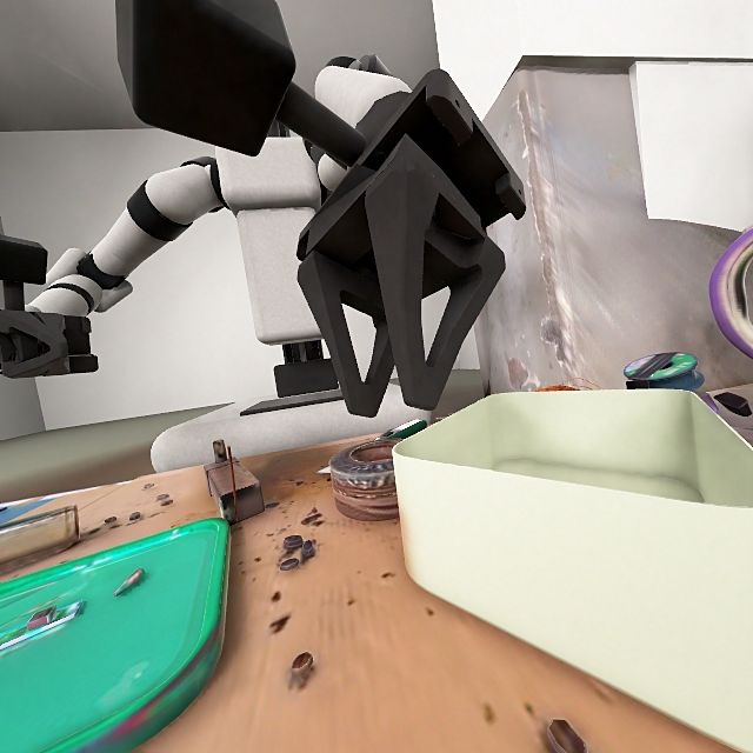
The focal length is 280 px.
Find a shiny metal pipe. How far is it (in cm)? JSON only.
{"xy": [14, 540], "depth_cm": 20.8}
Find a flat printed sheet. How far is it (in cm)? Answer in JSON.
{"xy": [20, 507], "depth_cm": 34.3}
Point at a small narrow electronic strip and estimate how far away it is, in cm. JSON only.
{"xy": [58, 615], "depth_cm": 14.6}
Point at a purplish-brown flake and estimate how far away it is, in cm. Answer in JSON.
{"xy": [565, 737], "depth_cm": 7.9}
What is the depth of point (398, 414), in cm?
48.5
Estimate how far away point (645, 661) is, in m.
0.083
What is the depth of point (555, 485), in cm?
9.3
